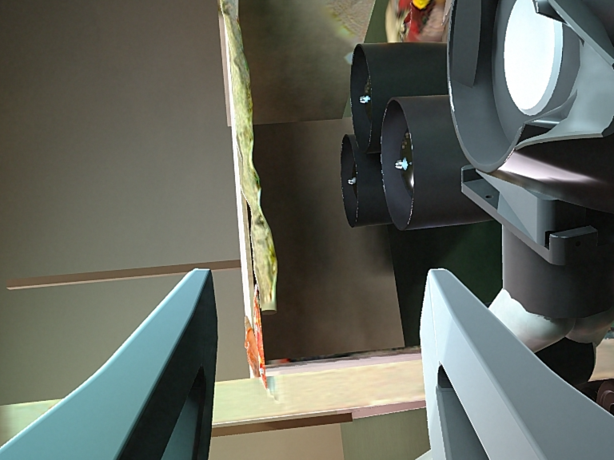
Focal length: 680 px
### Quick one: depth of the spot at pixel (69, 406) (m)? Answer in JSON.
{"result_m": 0.067}

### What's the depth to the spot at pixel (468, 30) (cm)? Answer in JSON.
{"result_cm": 23.8}

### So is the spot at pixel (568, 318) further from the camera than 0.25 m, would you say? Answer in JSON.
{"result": true}

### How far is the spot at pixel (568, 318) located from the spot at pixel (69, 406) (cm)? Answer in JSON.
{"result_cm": 31.3}

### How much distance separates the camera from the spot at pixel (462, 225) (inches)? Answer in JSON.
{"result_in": 41.2}

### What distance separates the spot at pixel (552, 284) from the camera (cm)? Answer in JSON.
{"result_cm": 32.4}

